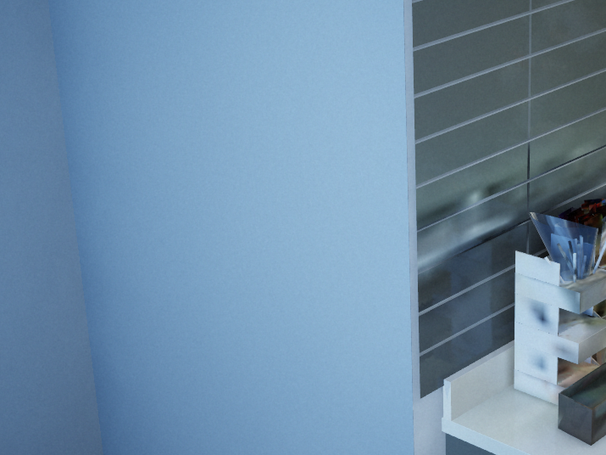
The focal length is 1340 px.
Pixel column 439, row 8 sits 2.9 m from the camera.
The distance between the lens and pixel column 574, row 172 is 3.4 m.
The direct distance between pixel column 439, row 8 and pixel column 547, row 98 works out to 0.5 m.
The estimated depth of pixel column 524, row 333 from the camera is 3.3 m.
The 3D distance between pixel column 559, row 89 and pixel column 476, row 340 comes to 0.6 m.
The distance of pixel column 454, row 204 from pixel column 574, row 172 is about 0.5 m.
